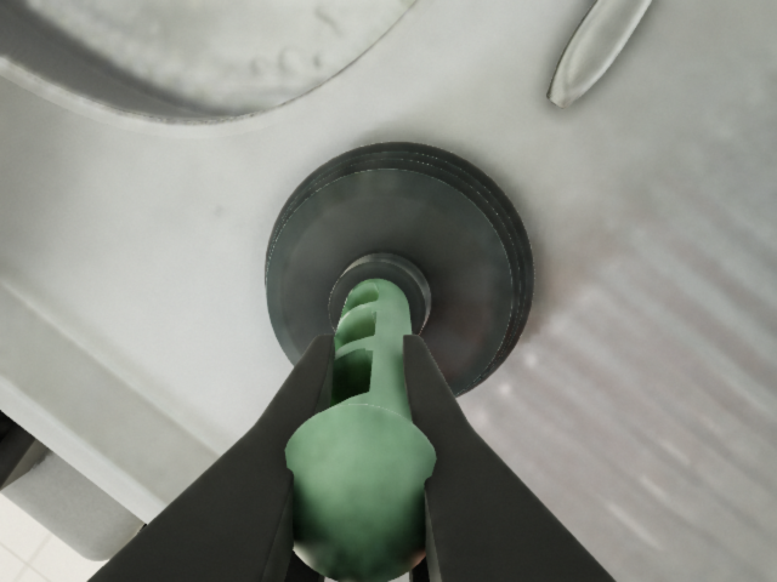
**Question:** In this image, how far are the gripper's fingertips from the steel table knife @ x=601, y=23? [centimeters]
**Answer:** 16.9

